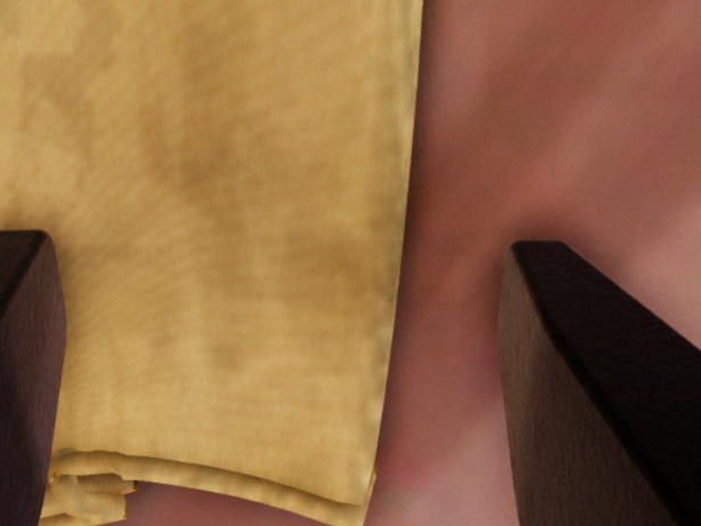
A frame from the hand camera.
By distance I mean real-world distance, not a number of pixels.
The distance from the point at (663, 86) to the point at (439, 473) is 46 millimetres.
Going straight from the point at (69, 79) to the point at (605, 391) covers 43 millimetres.
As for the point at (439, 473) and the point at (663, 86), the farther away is the point at (439, 473).
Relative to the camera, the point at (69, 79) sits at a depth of 77 millimetres.
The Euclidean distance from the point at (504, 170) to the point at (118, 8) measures 33 millimetres.
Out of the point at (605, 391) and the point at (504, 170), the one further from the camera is the point at (504, 170).
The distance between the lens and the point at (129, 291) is 89 millimetres.
